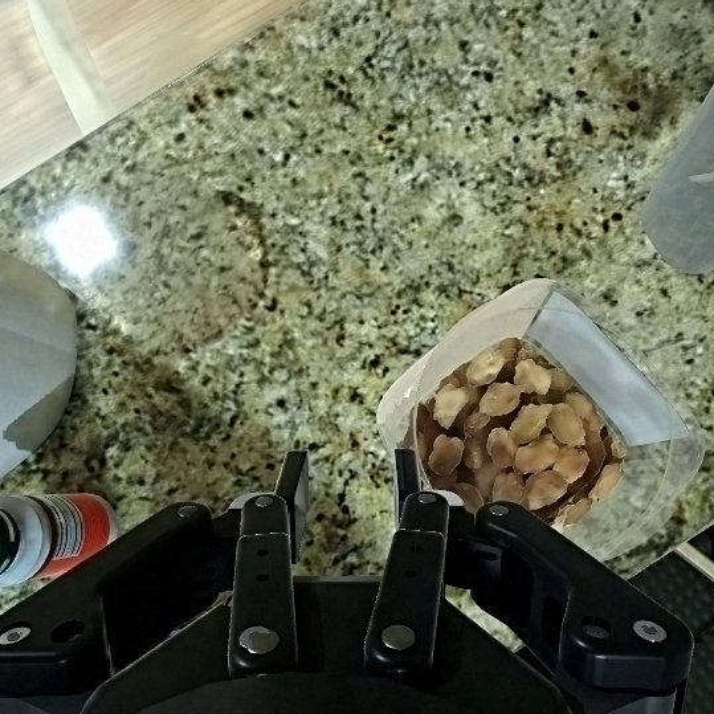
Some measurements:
The real-world distance between the walnut near x=506, y=399 and the spot at pixel x=131, y=353 is approximately 27.5 centimetres.
From the viewpoint of this photo, the walnut near x=506, y=399 is 33.0 centimetres away.
The 3D distance between the spot at pixel x=482, y=126 and the spot at pixel x=594, y=663 comes to 40.7 centimetres.
Of the spot at pixel x=681, y=697 and the spot at pixel x=529, y=606, the camera is closer to the spot at pixel x=681, y=697.
Of the spot at pixel x=167, y=70 and the spot at pixel x=131, y=353, the one sitting further away is the spot at pixel x=167, y=70.
